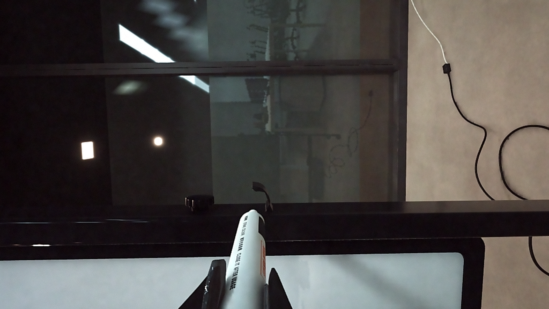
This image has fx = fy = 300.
<question>For this image, is the black cable at (447,65) less than 60 cm away from the camera?</question>
<answer>No.</answer>
<question>Need the closer of the spot at pixel (476,44) and the spot at pixel (364,188) to the camera. Tell me briefly.</question>
<answer>The spot at pixel (476,44), by the look of it.</answer>
<question>Tell me the distance between the spot at pixel (49,214) and the black cable at (447,65). No need to be exact. Tell me briefly.</question>
<answer>Close to 157 cm.</answer>
<question>Looking at this photo, what's the depth of the spot at pixel (454,276)? No need to be exact. Tell me briefly.</question>
<answer>26 cm, roughly.</answer>
<question>The spot at pixel (49,214) and the spot at pixel (493,266): how much farther off is the second one? No need to be exact. Tell me briefly.</question>
<answer>Around 90 cm, I think.</answer>
